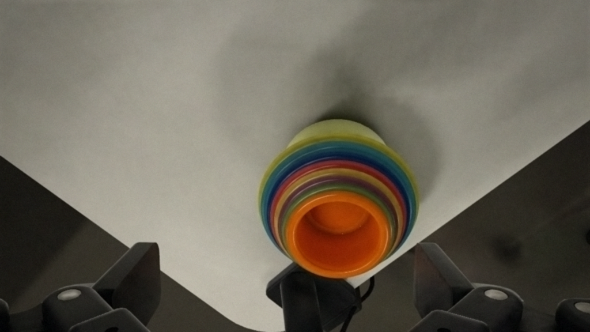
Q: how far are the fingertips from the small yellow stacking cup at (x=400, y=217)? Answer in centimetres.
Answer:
8.0 cm
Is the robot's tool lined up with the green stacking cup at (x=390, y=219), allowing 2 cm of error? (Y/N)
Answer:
N
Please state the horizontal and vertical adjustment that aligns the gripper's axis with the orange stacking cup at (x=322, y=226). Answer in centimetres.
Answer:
right: 1.8 cm, down: 1.8 cm
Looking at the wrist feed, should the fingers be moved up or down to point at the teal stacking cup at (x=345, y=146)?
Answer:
up
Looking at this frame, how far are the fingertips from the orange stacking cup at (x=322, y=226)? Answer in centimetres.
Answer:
8.8 cm
